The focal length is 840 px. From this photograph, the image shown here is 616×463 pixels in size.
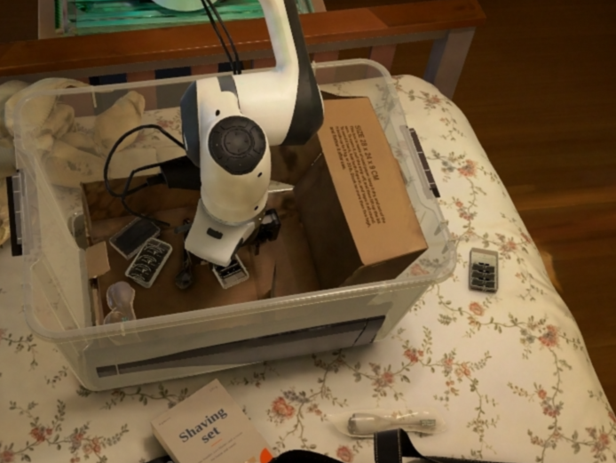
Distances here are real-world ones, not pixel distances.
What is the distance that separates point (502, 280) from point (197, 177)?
1.770ft

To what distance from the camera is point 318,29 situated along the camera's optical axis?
150.9 centimetres

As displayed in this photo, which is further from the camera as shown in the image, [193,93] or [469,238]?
[469,238]

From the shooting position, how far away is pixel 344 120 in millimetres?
1205

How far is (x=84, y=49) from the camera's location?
141.8 centimetres

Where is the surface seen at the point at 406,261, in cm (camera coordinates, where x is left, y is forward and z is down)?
(-13.2, 112.7, 4.1)

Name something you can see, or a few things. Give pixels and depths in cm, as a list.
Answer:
- razor cartridge pack (488, 269): 136.7 cm

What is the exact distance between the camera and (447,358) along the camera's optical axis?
50.41 inches

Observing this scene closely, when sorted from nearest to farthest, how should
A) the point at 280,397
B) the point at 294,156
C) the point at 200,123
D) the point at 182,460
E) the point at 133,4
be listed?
the point at 200,123 < the point at 182,460 < the point at 280,397 < the point at 294,156 < the point at 133,4

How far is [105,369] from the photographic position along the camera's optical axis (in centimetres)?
111.5

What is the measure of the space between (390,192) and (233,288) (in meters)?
0.32

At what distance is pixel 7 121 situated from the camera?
124.3 cm

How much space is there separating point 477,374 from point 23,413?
662mm

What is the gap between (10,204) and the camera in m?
1.08

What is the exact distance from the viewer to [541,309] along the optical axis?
1345 millimetres

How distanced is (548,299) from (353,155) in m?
0.43

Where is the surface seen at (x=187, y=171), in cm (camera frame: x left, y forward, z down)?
(16.5, 114.8, -8.3)

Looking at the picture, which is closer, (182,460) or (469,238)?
(182,460)
